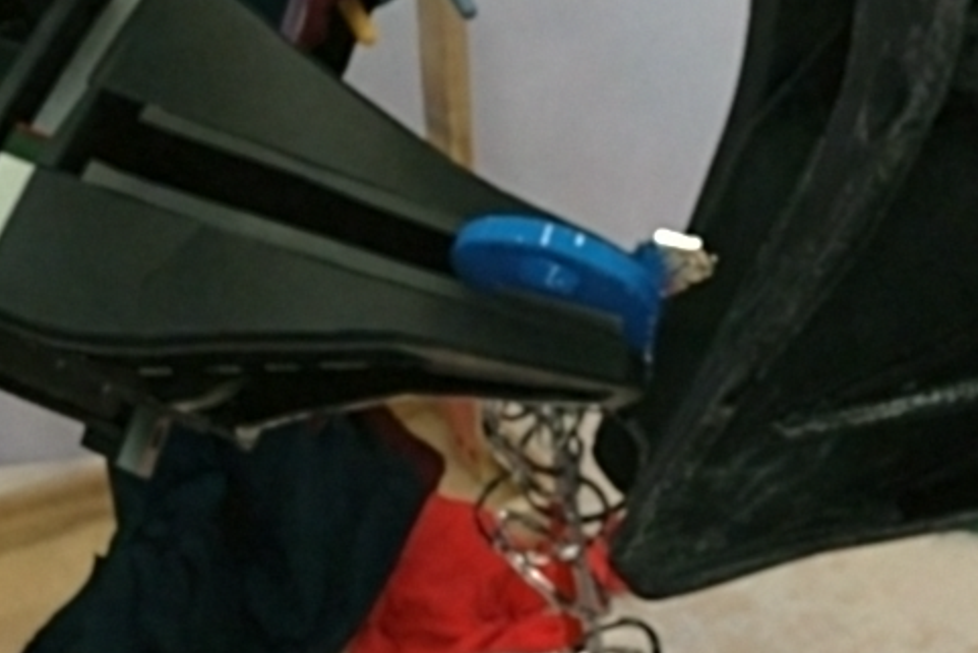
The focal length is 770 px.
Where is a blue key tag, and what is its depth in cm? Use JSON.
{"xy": [627, 302], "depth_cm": 7.6}
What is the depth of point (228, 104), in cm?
8.9
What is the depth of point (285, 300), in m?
0.082
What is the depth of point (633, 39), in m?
0.685
